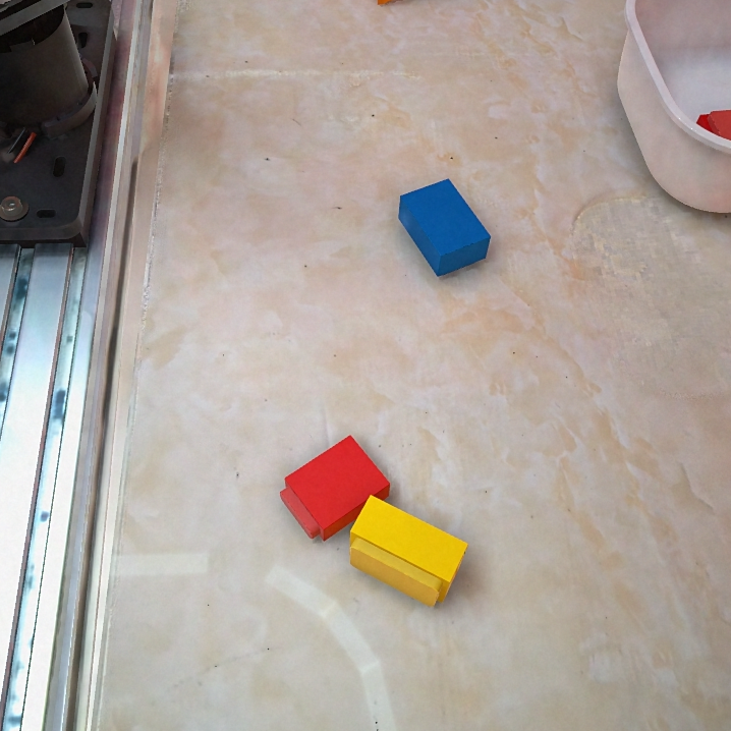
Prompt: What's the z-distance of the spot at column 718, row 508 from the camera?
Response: 408 millimetres

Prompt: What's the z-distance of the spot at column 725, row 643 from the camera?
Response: 374 millimetres

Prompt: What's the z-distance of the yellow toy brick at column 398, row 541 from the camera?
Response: 361 millimetres

